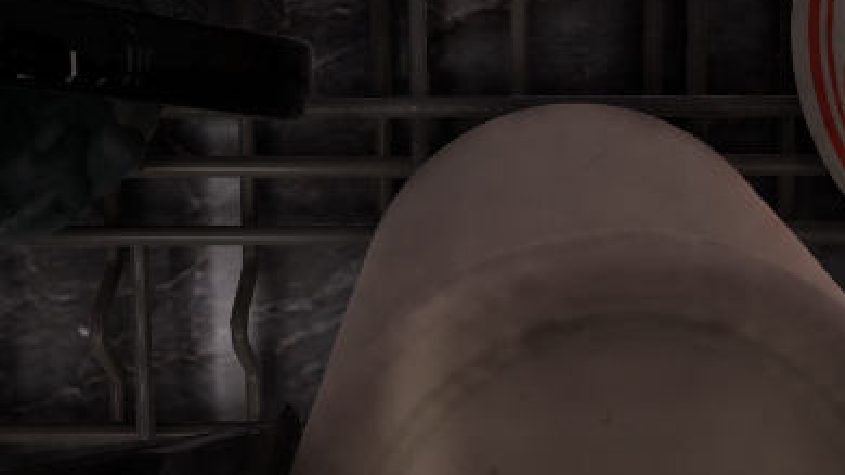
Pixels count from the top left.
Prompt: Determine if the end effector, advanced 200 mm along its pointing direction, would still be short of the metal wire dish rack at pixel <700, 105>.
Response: No

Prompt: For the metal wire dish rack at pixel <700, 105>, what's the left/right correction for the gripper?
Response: From here, 24 mm right.

